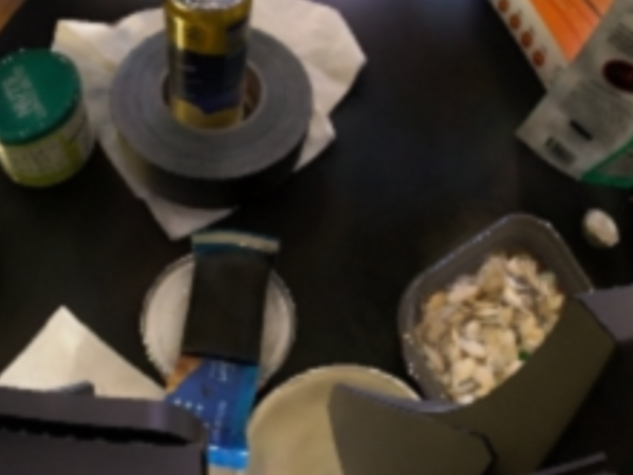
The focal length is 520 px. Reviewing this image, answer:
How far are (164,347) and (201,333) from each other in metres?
0.03

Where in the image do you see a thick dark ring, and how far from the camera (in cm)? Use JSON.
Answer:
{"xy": [276, 107], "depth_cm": 36.9}

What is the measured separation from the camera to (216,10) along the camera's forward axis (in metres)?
0.27

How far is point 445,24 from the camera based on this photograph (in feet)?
1.70

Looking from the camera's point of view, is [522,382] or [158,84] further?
[158,84]

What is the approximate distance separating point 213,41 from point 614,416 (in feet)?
0.95

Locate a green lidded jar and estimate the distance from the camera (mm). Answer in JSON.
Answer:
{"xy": [78, 144], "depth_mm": 349}

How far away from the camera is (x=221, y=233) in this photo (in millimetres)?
287

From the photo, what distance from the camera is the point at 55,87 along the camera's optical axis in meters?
0.32

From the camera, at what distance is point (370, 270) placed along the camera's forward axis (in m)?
0.38

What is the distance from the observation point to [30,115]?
305 mm

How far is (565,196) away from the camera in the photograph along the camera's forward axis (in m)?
0.45

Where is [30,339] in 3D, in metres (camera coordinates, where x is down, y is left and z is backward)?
(0.076, 0.189, -0.310)

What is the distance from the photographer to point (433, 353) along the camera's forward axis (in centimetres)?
31.2

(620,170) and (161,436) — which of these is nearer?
(161,436)

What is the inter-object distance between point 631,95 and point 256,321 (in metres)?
0.33

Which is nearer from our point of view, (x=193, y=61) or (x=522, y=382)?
(x=522, y=382)

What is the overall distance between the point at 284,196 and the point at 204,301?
143mm

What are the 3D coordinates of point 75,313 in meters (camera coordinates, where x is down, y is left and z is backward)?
(0.056, 0.161, -0.325)
